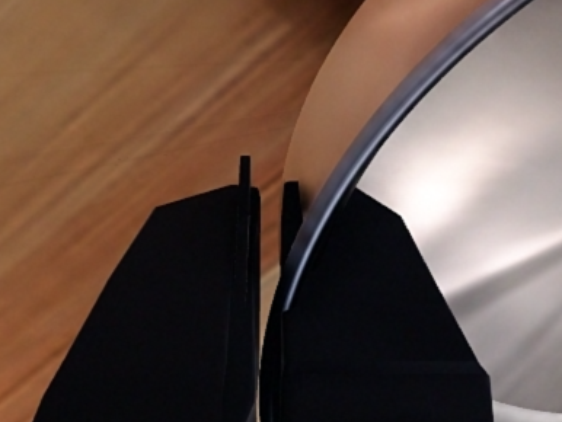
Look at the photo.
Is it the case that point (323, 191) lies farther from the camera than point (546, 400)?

No

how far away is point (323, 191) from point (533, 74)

About 40 millimeters, straight-line.

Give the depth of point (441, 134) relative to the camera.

It's about 115 millimeters away.

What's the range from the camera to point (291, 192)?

Close to 102 millimeters.

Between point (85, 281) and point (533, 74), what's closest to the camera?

It looks like point (533, 74) is nearer.

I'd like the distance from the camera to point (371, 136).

Its depth is about 78 millimeters.

